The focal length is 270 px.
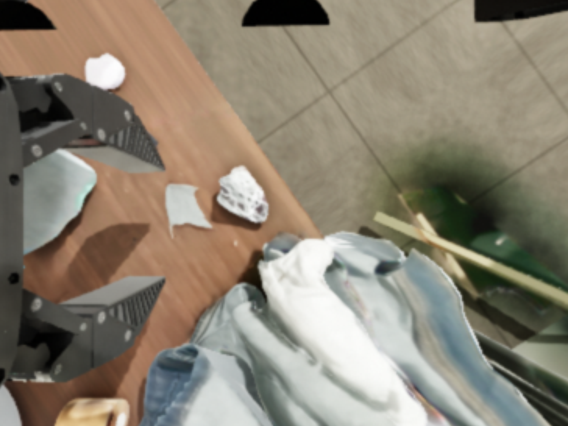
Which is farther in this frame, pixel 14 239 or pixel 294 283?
pixel 294 283

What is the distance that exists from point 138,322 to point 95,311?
3.8 centimetres

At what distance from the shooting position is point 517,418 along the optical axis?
0.608 feet

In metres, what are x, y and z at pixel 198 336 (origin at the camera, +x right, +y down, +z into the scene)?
(-0.072, 0.102, 0.215)

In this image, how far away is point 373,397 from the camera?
0.511 feet

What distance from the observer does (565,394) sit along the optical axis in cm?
23.6

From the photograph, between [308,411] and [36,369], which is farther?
[308,411]

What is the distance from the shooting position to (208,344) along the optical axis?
192 mm

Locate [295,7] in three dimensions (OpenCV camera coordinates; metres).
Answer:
(0.001, -0.013, 0.018)

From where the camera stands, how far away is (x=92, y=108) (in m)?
0.11

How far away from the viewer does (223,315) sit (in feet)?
0.72

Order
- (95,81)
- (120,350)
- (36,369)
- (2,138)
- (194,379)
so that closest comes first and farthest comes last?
(2,138), (36,369), (120,350), (194,379), (95,81)

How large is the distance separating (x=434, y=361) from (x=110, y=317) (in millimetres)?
197

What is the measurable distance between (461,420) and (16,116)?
257mm

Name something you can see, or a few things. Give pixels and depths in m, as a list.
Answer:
- grey fabric scrap [181, 194]: 0.229 m

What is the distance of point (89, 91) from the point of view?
0.11 metres

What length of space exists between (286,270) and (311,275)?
0.069 ft

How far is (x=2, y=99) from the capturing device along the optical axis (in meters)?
0.06
